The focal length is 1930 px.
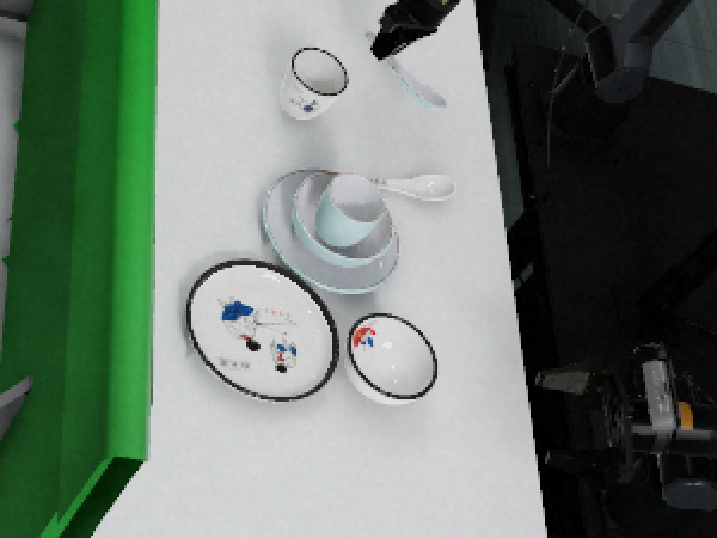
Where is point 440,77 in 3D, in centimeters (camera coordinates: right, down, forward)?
(11.1, -25.7, 258.3)

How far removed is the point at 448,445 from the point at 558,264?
0.365 meters

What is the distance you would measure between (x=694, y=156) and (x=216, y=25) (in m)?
0.728

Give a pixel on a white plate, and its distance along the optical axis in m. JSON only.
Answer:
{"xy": [247, 314], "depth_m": 2.199}

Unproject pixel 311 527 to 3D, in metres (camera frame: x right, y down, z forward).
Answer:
(-0.050, 0.278, 2.089)

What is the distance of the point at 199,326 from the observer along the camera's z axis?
2.160 meters

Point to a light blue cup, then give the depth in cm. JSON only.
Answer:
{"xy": [338, 209], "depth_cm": 224.6}

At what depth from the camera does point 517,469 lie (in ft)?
7.409

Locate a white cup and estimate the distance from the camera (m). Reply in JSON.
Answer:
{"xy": [309, 82], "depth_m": 2.435}

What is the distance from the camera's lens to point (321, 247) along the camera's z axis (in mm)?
2253

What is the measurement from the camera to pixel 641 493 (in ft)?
7.307

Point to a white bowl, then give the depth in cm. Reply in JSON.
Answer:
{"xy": [405, 362], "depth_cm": 225.0}

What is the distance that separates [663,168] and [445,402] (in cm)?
60.5

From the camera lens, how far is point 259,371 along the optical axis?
7.088 feet

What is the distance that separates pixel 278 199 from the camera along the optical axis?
2318mm

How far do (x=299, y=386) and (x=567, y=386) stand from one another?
30.0 centimetres

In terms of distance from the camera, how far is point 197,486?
2054 millimetres

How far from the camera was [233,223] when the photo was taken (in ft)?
7.482
